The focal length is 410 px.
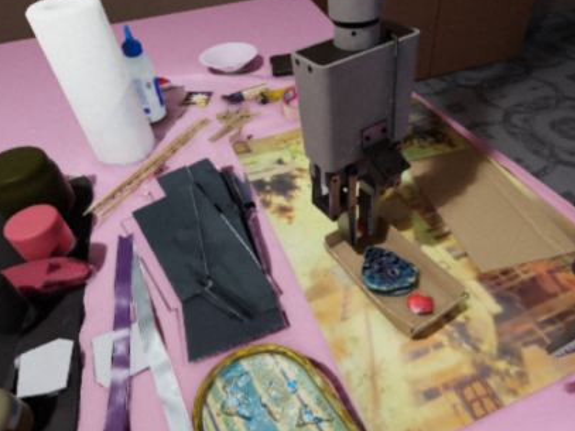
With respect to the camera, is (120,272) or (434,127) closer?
(120,272)

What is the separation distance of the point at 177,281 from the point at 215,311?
5.9 cm

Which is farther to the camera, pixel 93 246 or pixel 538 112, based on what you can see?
pixel 538 112

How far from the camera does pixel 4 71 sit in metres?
0.94

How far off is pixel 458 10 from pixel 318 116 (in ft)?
6.44

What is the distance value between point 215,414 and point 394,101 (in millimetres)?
302

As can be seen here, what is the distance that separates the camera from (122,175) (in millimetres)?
620

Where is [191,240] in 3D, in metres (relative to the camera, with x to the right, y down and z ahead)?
(-0.111, 0.029, 0.482)

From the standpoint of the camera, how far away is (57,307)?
459mm

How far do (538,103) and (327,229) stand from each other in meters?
1.89

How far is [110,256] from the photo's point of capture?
19.95 inches

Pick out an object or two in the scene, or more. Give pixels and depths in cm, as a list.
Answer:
- flat brown cardboard sheet (451,180): 53.7 cm
- dark blue ornament (390,279): 41.4 cm
- dark card (170,242): 48.7 cm
- white cylinder (113,92): 56.8 cm

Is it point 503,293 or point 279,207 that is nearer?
point 503,293

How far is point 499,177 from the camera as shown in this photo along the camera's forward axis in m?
0.53

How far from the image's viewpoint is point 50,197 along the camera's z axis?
53.5 centimetres

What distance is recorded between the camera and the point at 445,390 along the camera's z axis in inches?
13.84

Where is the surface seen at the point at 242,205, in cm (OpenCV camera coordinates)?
(-5.7, -1.3, 51.9)

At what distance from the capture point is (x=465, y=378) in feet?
1.17
